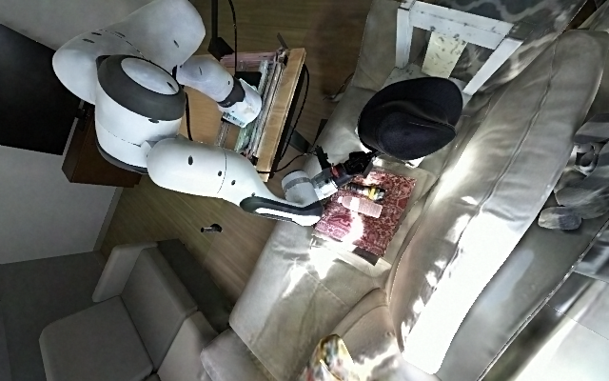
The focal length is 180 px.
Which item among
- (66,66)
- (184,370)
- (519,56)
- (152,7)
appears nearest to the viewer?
(66,66)

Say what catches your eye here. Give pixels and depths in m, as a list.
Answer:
- sofa back cushion [488, 182]: 0.482 m
- plastic bottle [361, 205]: 0.799 m
- pillow [393, 168]: 0.814 m
- black hat [429, 110]: 0.441 m
- white chair [452, 29]: 0.393 m

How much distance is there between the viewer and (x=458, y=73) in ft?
2.15

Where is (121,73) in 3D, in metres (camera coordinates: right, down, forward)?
(-0.251, -0.160, 0.241)

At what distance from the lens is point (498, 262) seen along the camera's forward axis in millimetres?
442

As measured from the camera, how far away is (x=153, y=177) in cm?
29.9

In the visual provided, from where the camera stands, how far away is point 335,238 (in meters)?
0.81

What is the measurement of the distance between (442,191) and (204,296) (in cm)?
197.5

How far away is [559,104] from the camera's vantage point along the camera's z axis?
0.43m

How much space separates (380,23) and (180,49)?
0.81m

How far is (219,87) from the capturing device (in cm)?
59.6

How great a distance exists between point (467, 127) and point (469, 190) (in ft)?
1.31

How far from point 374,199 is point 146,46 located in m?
0.84

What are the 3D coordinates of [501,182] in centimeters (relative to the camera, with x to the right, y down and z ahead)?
(51.6, -2.1, 46.0)

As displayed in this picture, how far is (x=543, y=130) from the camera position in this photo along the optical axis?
0.43 metres

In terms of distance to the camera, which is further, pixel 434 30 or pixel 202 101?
pixel 202 101

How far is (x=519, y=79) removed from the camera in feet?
1.69

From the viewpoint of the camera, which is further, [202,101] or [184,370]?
[184,370]
